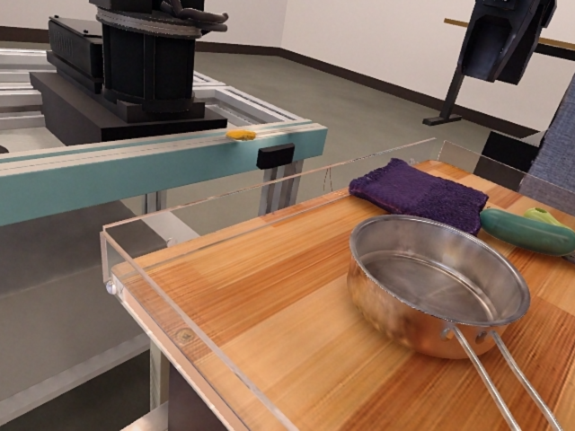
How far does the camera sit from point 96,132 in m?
0.371

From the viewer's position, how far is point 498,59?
19.9 cm

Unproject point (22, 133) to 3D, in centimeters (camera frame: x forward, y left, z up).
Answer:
(45.1, 29.3, 9.1)

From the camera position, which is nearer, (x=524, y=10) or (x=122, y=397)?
(x=524, y=10)

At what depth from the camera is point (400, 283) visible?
23.8 cm

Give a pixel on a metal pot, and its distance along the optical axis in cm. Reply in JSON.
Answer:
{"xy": [471, 302], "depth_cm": 23.3}

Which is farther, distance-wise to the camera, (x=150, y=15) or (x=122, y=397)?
(x=122, y=397)

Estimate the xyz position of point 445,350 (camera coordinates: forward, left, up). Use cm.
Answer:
(18.5, -7.5, -6.4)

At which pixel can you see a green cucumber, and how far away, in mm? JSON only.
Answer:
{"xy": [531, 236], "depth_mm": 292}

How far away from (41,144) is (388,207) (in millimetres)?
371

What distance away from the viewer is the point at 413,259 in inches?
10.36

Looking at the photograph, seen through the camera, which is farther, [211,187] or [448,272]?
[211,187]

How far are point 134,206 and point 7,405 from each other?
838mm

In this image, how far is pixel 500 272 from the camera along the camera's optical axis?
0.225m

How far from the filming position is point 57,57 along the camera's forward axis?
45.8 centimetres

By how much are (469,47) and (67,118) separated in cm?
38.3

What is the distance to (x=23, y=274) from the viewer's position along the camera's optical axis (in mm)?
449

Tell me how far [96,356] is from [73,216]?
0.636ft

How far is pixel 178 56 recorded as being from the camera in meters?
0.380
